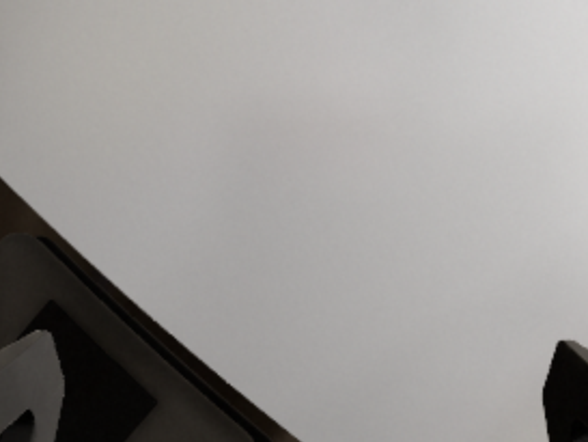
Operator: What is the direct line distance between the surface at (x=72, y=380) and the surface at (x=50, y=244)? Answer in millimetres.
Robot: 250 millimeters
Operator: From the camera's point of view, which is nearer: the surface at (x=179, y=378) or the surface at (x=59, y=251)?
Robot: The surface at (x=179, y=378)
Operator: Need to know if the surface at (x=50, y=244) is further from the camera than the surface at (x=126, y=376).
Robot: Yes
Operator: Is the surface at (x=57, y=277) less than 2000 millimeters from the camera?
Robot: Yes
